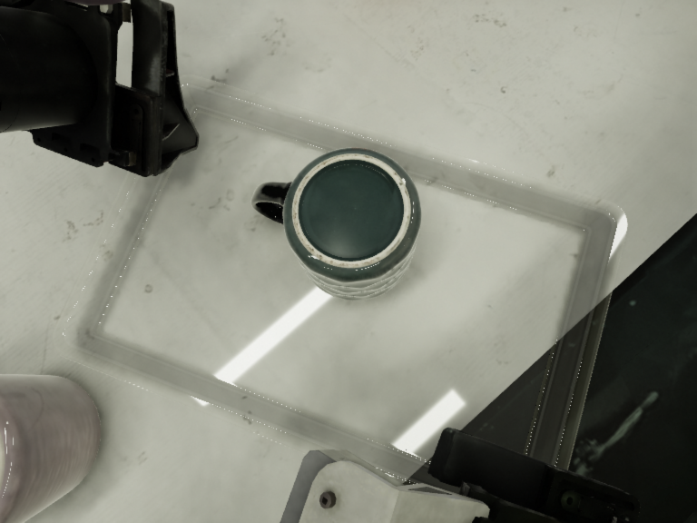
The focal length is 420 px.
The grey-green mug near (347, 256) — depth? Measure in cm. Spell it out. twenty-four centimetres
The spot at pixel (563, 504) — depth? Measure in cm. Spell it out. nineteen centimetres
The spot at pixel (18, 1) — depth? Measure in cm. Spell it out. twenty-one centimetres
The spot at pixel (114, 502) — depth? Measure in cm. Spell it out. thirty-one centimetres
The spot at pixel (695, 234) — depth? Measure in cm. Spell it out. thirty-three centimetres
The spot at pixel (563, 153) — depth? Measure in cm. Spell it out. thirty-four centimetres
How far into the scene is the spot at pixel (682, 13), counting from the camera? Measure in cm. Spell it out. thirty-six centimetres
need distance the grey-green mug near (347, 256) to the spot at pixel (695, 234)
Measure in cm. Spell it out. twenty-eight centimetres
